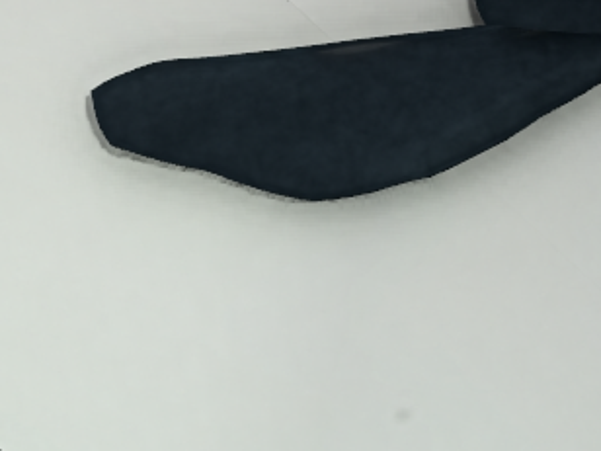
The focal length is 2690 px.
What's the range from the camera to point (x=553, y=108) (centimeters)?
33 cm

What distance is point (x=361, y=112) from the camera at (centimeters)?
33 cm

Quick one: depth of point (x=553, y=104) (centimeters)?
33 cm

From the camera, how far is point (x=258, y=174) (centimeters)?
33 cm

Between point (x=553, y=108) and point (x=289, y=161), how far is it (centimeters)?
3 cm

i need the depth for point (x=289, y=161)
In centimeters, please.
33 cm

